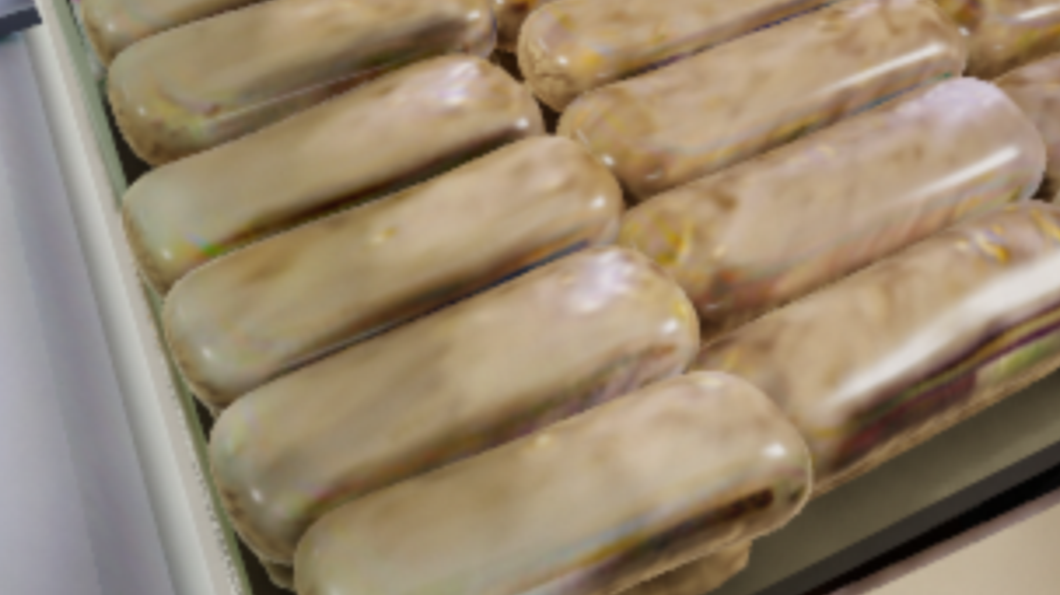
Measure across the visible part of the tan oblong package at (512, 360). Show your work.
True size ~ 14.3 cm
Edges: (220, 501), (674, 282)
Size in the image = sqrt((674 - 220)**2 + (501 - 282)**2) = 504 px
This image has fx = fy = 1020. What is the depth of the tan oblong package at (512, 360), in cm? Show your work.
Distance = focal length * true size / size in the image = 1020 * 14.3 / 504 = 28.9 cm
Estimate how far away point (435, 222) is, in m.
0.31
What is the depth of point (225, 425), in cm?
28.0
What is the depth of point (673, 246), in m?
0.31
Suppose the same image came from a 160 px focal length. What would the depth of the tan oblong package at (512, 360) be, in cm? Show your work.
Distance = focal length * true size / size in the image = 160 * 14.3 / 504 = 4.5 cm
